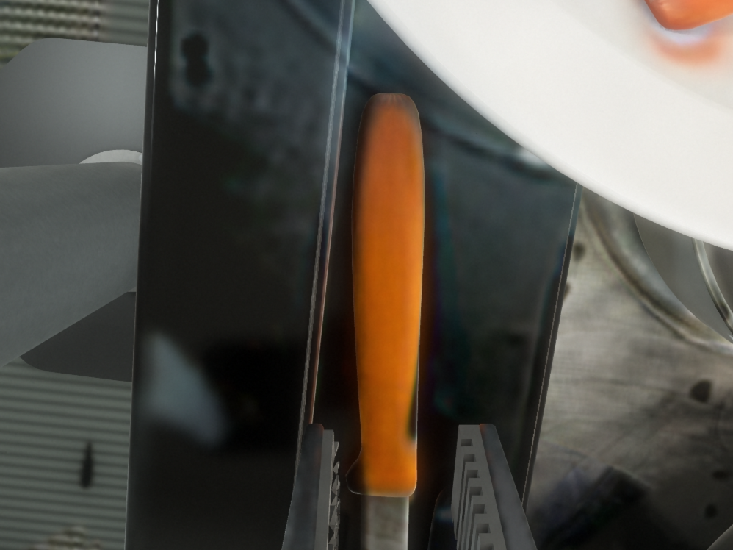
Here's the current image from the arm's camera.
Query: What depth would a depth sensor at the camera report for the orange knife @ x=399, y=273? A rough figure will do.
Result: In camera coordinates, the orange knife @ x=399, y=273 has a depth of 16 cm.
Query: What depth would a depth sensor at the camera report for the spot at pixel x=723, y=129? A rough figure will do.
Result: In camera coordinates, the spot at pixel x=723, y=129 has a depth of 10 cm.
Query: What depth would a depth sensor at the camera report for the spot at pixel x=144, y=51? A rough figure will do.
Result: In camera coordinates, the spot at pixel x=144, y=51 has a depth of 95 cm.
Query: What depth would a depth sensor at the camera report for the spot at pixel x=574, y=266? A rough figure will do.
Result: In camera coordinates, the spot at pixel x=574, y=266 has a depth of 33 cm.
